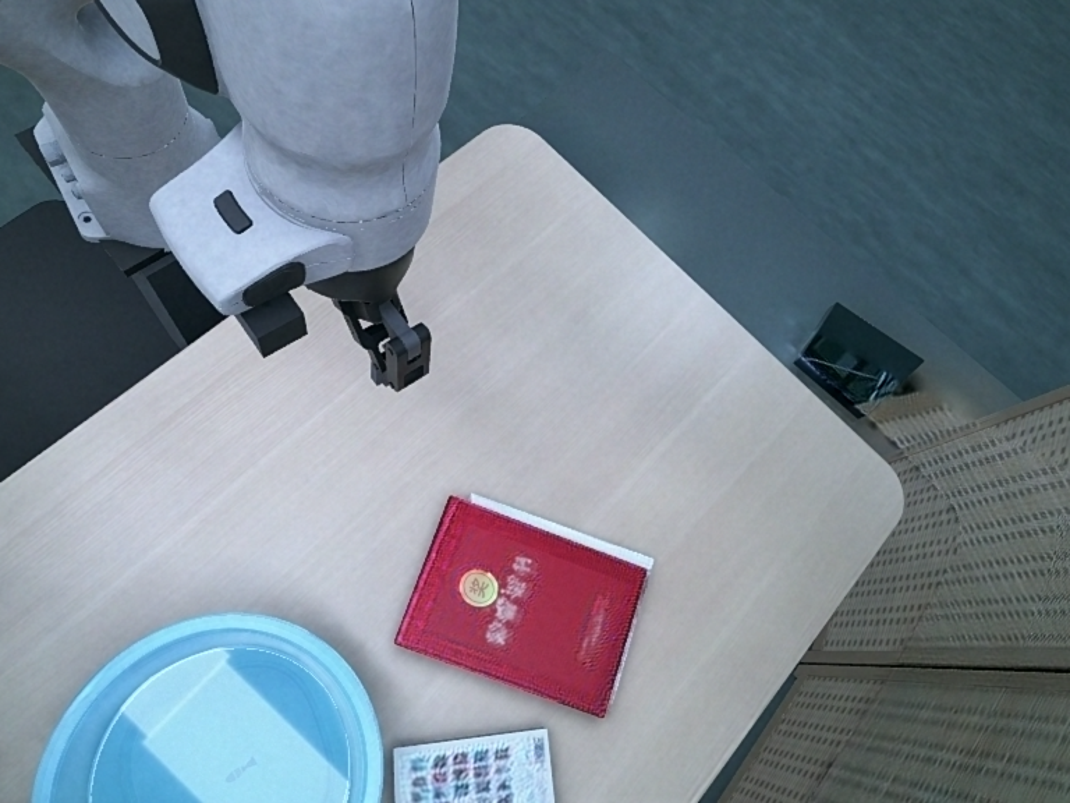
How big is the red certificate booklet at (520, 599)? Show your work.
True span ~ 22.7 cm
Endpoints: (422, 564), (631, 639)
Apparent span = sqrt((631 - 422)**2 + (639 - 564)**2) = 222 px
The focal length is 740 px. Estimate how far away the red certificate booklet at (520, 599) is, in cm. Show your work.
Distance = focal length * true span / apparent span = 740 * 22.7 / 222 = 75.7 cm
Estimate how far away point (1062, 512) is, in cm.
109.4
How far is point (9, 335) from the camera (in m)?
1.287
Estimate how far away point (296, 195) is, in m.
0.317
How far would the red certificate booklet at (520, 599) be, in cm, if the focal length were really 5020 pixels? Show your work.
Distance = focal length * true span / apparent span = 5020 * 22.7 / 222 = 513.3 cm
